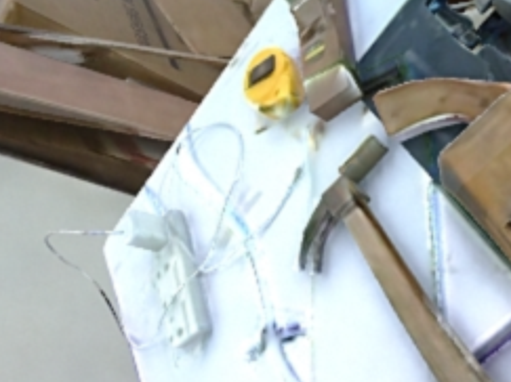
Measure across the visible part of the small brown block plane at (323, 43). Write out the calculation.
Physical size ~ 4.8 cm
Edges: (299, 50), (353, 36)
Size in the image = sqrt((353 - 299)**2 + (50 - 36)**2) = 56 px
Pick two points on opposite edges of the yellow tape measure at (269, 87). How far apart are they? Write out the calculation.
Physical size ~ 5.8 cm
Edges: (251, 106), (296, 61)
Size in the image = sqrt((296 - 251)**2 + (106 - 61)**2) = 64 px
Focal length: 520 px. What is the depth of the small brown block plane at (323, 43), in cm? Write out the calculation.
Depth = focal length * physical size / size in the image = 520 * 4.8 / 56 = 44.6 cm
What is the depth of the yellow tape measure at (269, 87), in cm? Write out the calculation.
Depth = focal length * physical size / size in the image = 520 * 5.8 / 64 = 47.1 cm
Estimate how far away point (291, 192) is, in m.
0.472
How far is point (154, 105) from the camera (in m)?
1.177
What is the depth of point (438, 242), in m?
0.361
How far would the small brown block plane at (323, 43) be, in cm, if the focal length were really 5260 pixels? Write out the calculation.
Depth = focal length * physical size / size in the image = 5260 * 4.8 / 56 = 450.9 cm
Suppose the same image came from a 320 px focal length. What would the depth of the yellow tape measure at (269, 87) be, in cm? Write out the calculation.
Depth = focal length * physical size / size in the image = 320 * 5.8 / 64 = 29.0 cm
